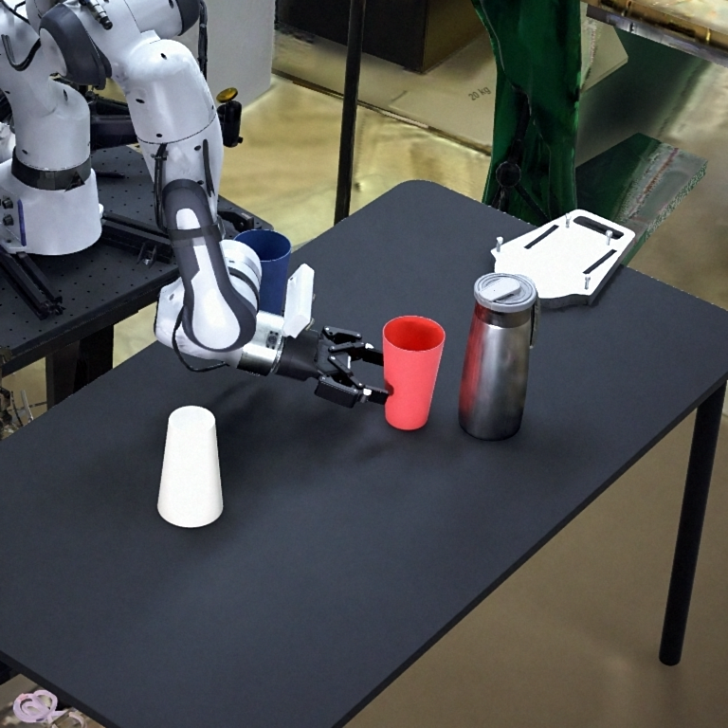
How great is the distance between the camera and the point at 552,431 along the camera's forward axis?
310.6 centimetres

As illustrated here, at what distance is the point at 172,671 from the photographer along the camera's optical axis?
2.664 m

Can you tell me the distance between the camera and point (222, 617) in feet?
9.017

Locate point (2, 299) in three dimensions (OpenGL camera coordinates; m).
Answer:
(-0.537, 0.096, -3.205)

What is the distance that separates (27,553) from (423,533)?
527 mm

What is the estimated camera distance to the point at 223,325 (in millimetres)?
2871

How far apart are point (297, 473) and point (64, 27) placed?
693 mm

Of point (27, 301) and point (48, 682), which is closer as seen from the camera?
point (48, 682)

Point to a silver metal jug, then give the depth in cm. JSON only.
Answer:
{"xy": [504, 361], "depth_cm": 299.7}

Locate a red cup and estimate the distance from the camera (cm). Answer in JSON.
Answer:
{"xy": [413, 391], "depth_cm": 303.9}

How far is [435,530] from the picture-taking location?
9.556ft

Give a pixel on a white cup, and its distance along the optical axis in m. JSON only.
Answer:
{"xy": [191, 480], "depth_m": 2.846}

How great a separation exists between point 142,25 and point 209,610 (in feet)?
2.482

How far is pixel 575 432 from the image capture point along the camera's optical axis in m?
3.108

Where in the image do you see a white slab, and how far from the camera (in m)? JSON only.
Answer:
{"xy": [542, 254], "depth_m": 3.446}

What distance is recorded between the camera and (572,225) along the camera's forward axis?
138.72 inches

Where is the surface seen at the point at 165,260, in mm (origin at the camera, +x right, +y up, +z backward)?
(-304, 159, -3309)

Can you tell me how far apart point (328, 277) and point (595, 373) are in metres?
0.461

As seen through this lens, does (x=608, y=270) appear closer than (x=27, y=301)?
No

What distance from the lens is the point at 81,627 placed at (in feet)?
8.914
